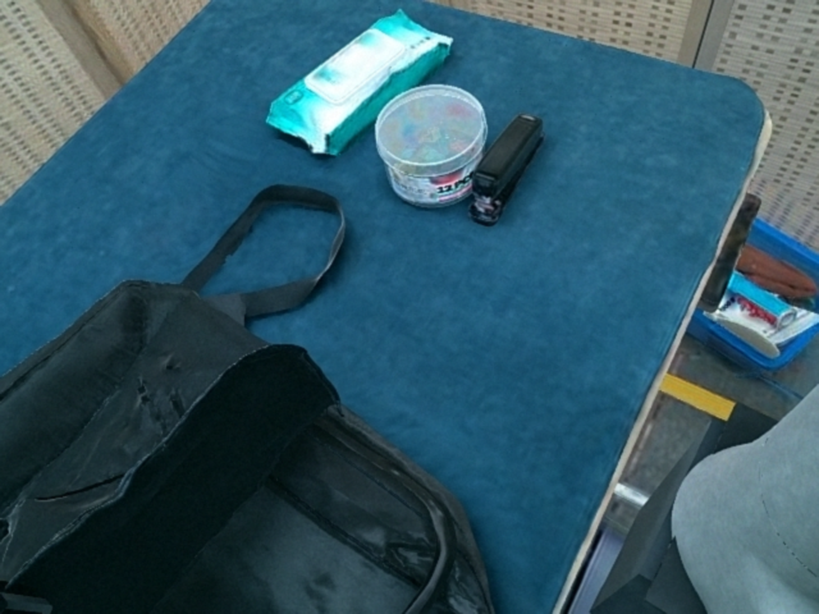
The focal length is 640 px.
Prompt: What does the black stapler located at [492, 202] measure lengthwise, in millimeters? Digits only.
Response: 127

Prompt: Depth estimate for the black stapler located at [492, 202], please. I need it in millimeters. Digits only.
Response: 630

